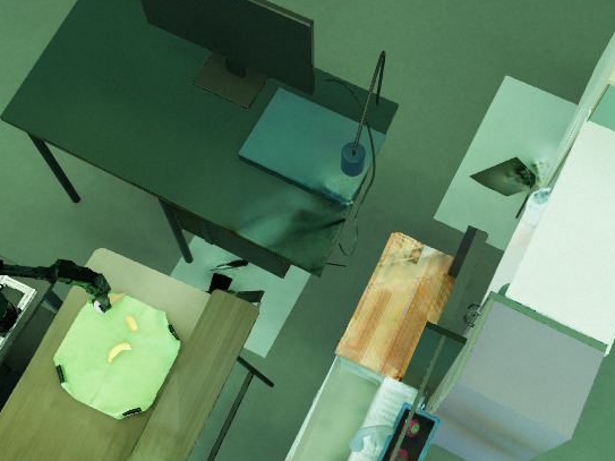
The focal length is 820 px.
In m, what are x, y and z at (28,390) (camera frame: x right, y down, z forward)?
(-0.709, 0.406, 2.073)

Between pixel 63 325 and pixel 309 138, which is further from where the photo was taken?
pixel 309 138

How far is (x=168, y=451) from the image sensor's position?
1889 mm

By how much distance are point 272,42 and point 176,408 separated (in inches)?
38.84

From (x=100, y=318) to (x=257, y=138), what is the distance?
2.274ft

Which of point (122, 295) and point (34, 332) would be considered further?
point (34, 332)

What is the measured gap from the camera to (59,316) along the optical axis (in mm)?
2146

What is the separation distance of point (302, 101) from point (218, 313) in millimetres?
764

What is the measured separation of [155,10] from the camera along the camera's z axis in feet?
7.719

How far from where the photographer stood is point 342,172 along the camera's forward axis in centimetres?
235.8

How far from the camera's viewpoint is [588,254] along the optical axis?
205.5 centimetres

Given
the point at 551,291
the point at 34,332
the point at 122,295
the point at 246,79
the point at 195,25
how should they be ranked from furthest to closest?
the point at 34,332
the point at 246,79
the point at 195,25
the point at 122,295
the point at 551,291

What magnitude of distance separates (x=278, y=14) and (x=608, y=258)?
103.5 centimetres

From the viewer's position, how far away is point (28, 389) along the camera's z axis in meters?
2.074

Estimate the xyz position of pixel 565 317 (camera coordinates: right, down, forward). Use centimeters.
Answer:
(63.0, 21.3, 199.3)

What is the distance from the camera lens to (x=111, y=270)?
2194 millimetres

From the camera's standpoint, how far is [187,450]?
6.199 feet

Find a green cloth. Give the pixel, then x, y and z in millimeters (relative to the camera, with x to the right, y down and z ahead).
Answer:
(126, 383), at (-461, 389, 2074)
